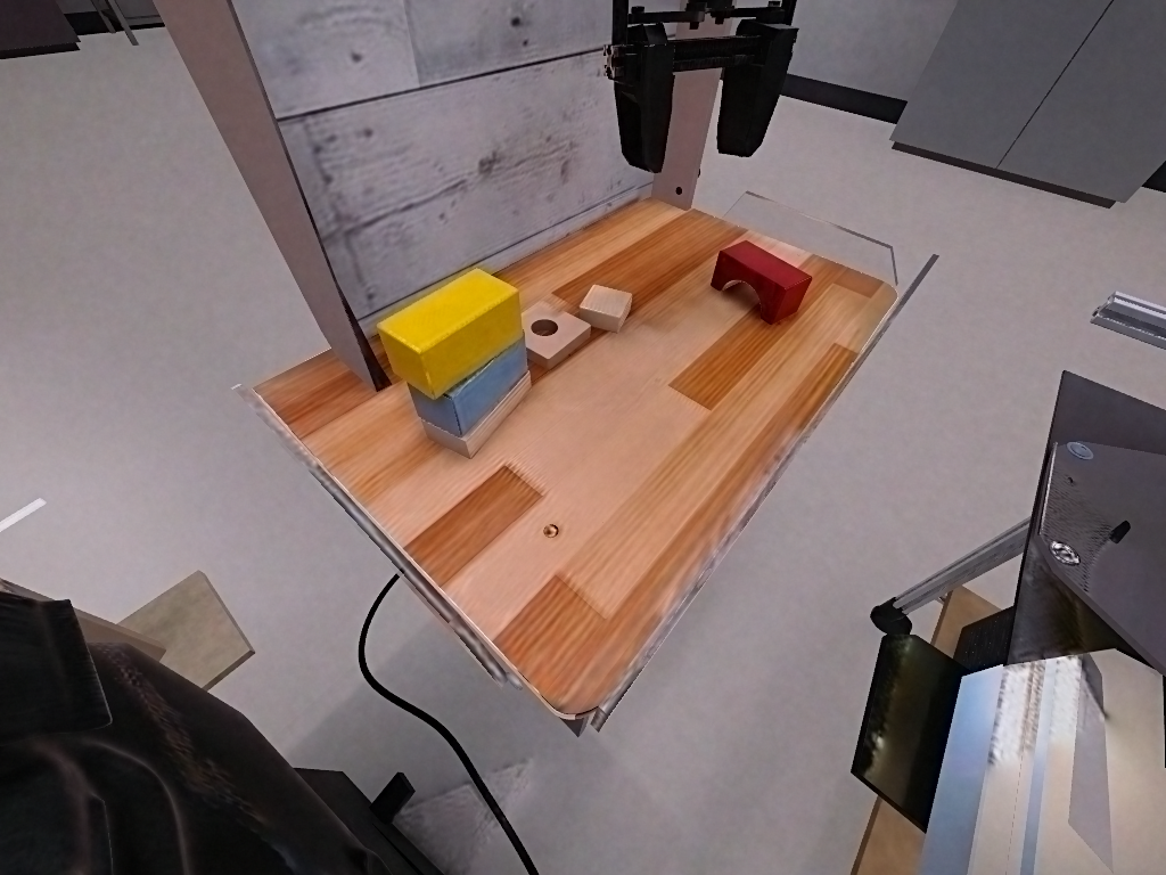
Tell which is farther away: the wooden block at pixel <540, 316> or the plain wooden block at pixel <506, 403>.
The wooden block, by depth.

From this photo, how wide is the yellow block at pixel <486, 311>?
3.9 cm wide.

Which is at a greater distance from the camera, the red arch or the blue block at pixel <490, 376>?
the red arch

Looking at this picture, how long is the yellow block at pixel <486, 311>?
My estimate is 6.6 cm.

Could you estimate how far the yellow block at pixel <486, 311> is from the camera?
About 19.8 cm from the camera.

